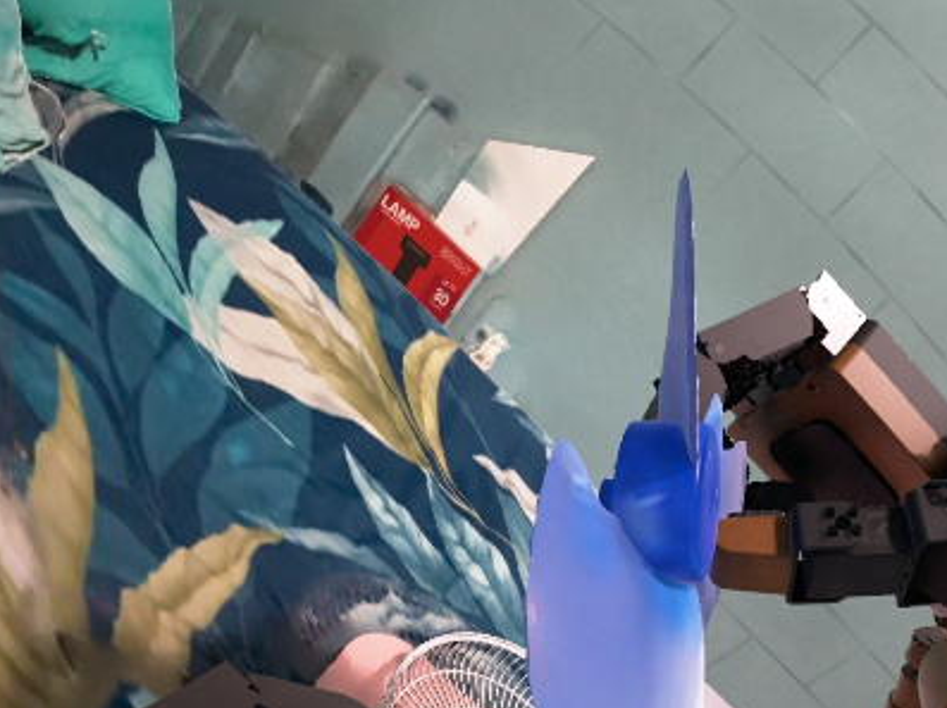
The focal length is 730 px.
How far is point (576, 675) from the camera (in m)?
0.14
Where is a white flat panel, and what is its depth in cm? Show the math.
Pixel: (471, 215)
Opposite edges: (458, 244), (542, 147)
Span in pixels = √((542 - 458)² + (244 - 147)²) = 128 px
Physical span ≈ 25.0 cm
Distance from the camera = focal length × physical span / span in pixels = 730 × 25.0 / 128 = 142.6 cm
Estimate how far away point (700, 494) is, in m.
0.19
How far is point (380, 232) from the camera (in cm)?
142.8
